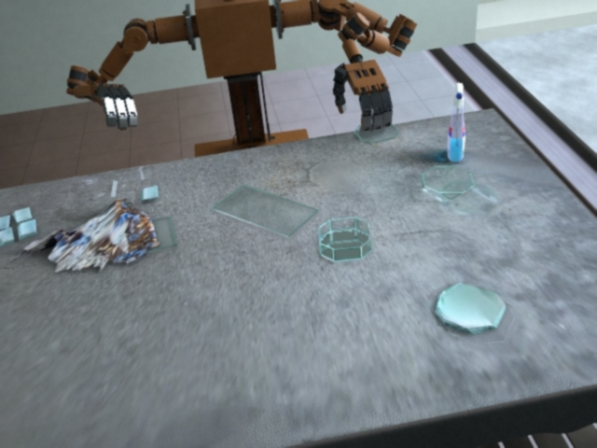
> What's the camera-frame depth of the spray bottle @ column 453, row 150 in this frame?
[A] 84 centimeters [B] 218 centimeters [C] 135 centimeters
[B] 218 centimeters
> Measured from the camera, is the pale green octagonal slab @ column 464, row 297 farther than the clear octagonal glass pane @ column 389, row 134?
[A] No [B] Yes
[A] No
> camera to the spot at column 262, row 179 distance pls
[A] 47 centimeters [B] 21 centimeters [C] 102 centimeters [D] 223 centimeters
[D] 223 centimeters
